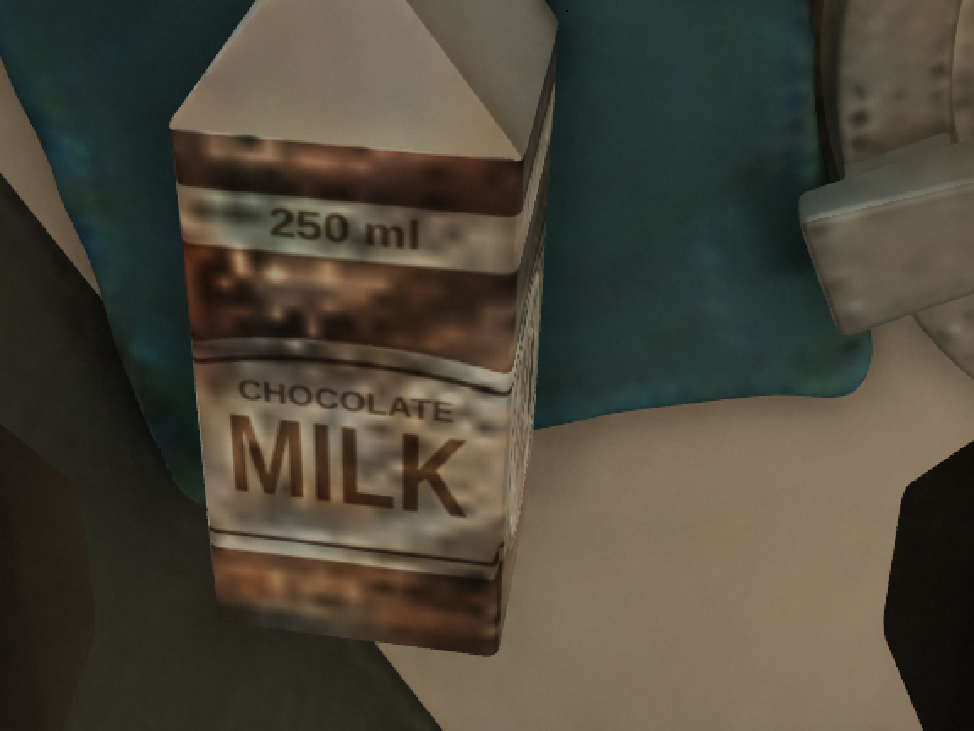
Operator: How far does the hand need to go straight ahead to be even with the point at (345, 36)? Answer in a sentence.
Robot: In the gripper's forward direction, the gap from the tips to the point at (345, 36) measures 2.6 in.
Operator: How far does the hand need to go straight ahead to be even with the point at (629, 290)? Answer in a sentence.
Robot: In the gripper's forward direction, the gap from the tips to the point at (629, 290) measures 4.1 in.
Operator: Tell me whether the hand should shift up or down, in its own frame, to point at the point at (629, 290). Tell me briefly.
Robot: The gripper should go down.
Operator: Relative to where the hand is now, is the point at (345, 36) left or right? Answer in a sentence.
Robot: The side of the gripper that the point at (345, 36) is on is the left.
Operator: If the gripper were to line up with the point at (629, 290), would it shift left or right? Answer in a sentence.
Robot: From the hand's current position, the point at (629, 290) is to the right.
